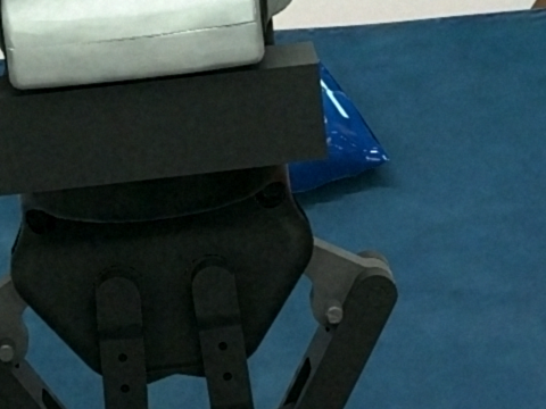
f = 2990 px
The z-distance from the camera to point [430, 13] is 242.0 centimetres.
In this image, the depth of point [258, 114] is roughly 74.9 centimetres.
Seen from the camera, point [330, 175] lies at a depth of 117.9 centimetres.
